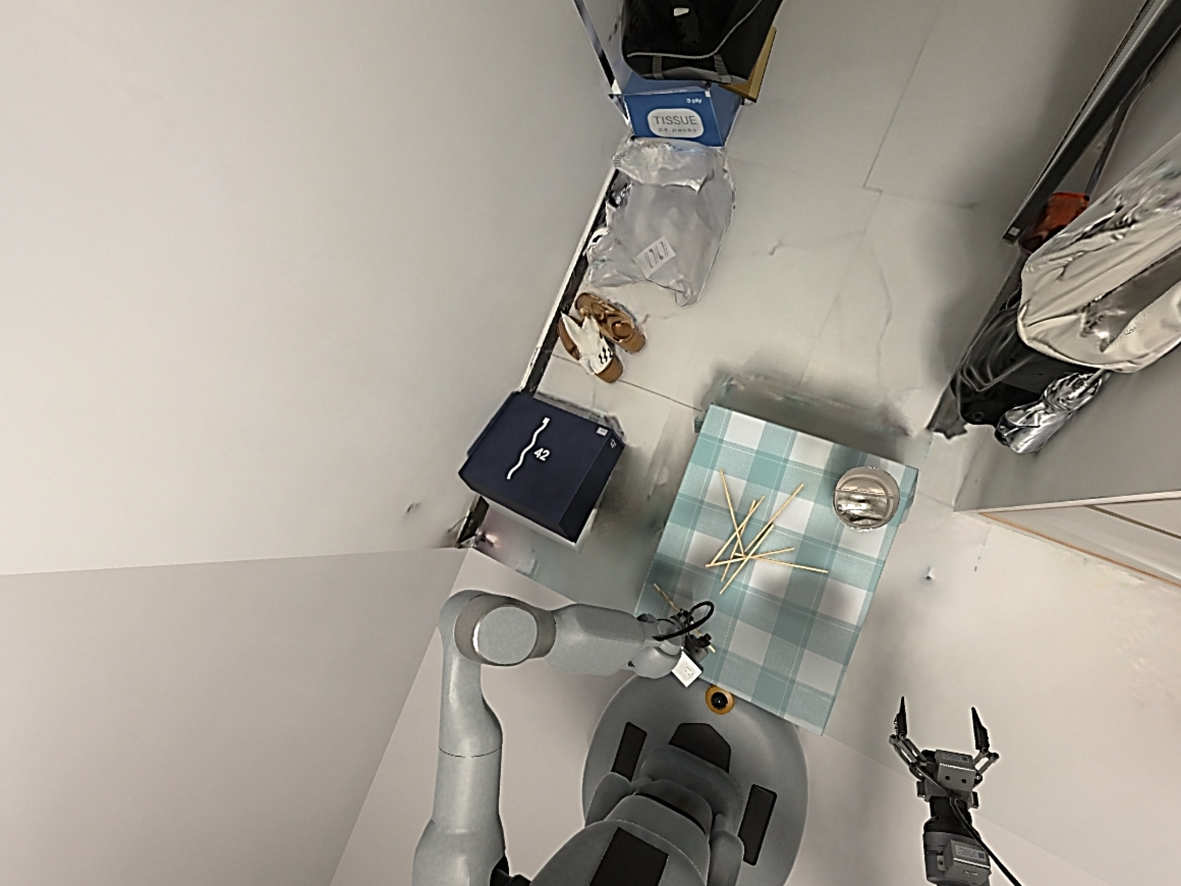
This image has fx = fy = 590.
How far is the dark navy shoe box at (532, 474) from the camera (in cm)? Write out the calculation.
Actual size ≈ 35.9 cm
Edges: (514, 512), (566, 410)
Apparent size = √((566 − 514)² + (512 − 410)²) = 114 px
Depth = focal length × actual size ÷ apparent size = 590 × 35.9 ÷ 114 = 185.8 cm
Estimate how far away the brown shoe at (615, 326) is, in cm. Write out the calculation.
Actual size ≈ 28.9 cm
Edges: (577, 297), (643, 347)
Apparent size = √((643 − 577)² + (347 − 297)²) = 83 px
Depth = focal length × actual size ÷ apparent size = 590 × 28.9 ÷ 83 = 205.4 cm
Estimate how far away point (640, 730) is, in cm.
151.6
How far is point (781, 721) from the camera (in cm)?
147.3
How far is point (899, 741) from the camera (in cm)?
90.2
